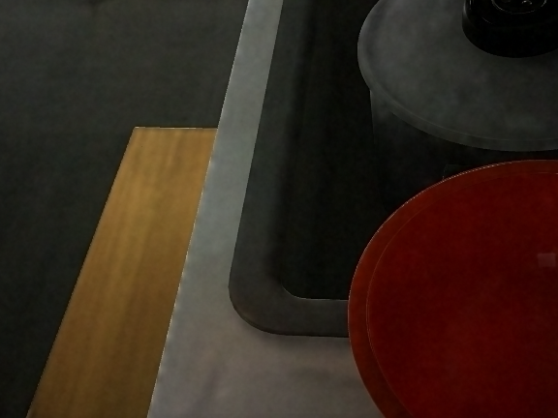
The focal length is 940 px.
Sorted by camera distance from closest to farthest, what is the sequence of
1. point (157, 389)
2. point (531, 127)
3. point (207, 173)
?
point (157, 389) < point (531, 127) < point (207, 173)

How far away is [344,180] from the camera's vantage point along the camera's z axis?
462 mm

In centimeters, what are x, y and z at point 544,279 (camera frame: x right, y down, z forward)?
(8.4, 2.2, 29.6)

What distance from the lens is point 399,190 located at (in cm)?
40.0

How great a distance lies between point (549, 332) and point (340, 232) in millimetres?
158

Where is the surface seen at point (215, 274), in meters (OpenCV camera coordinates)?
(-0.023, 0.023, 0.337)

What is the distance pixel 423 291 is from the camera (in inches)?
11.34

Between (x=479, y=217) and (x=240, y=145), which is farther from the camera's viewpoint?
(x=240, y=145)

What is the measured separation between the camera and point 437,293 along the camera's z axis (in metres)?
0.291

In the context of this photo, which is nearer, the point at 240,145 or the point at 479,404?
the point at 479,404

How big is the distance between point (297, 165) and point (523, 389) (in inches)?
5.27

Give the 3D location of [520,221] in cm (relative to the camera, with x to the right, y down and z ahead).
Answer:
(7.5, 0.4, 29.1)

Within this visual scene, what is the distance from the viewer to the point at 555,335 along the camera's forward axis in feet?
0.961

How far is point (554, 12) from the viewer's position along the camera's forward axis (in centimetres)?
35.3

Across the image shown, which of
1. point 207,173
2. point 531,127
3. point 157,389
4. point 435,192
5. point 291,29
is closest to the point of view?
point 435,192

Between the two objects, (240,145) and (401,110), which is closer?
(401,110)

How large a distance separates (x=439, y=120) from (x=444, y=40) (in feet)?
0.130

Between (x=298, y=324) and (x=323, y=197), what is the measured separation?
0.142 meters

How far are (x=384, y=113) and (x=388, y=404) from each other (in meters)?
0.170

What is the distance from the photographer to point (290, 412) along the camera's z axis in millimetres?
295

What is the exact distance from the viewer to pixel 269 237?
0.343 meters

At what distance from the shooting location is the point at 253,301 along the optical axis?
0.324 meters

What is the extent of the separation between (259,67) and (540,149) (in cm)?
13.6
